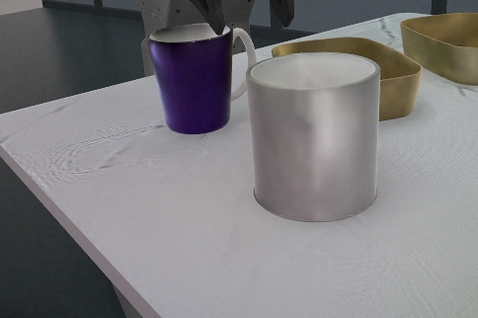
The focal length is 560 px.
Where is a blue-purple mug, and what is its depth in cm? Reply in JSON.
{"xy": [206, 83], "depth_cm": 48.9}
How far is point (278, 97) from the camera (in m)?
0.336
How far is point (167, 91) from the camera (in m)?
0.499
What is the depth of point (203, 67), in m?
0.482
